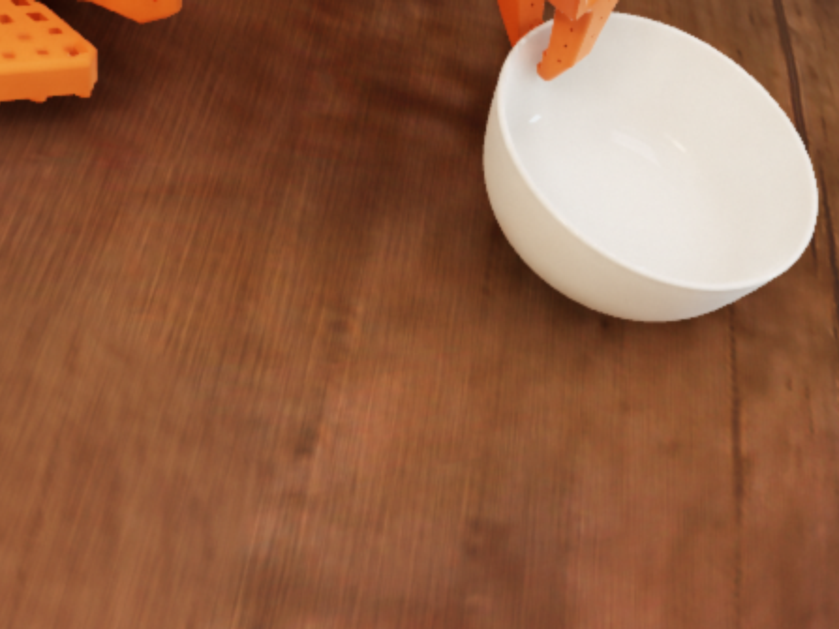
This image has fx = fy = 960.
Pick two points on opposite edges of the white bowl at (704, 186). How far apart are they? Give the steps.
Physical span ≈ 13.2 cm
Edges: (514, 45), (758, 288)
Span in the image = √((758 − 514)² + (288 − 45)²) = 344 px
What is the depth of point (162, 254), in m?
0.347
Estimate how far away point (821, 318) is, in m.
0.421
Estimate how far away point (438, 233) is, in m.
0.386
